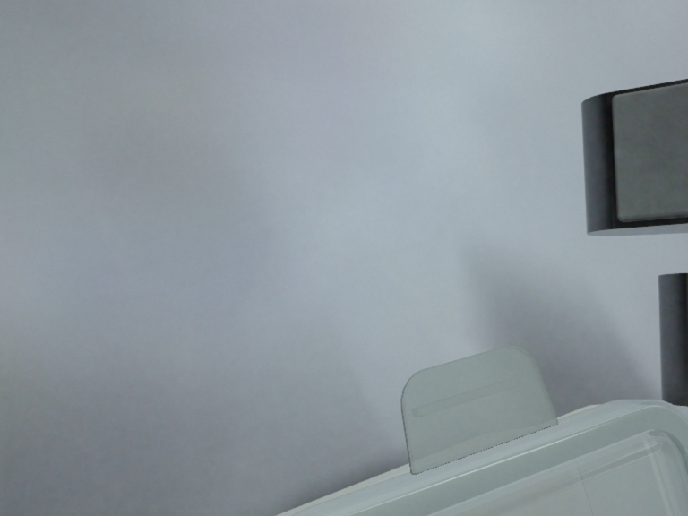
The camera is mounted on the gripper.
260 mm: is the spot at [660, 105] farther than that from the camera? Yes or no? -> No
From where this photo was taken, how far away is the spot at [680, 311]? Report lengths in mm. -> 166 mm
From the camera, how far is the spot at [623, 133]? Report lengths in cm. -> 15.4 cm
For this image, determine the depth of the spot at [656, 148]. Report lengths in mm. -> 151 mm
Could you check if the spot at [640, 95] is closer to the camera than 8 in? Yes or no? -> Yes
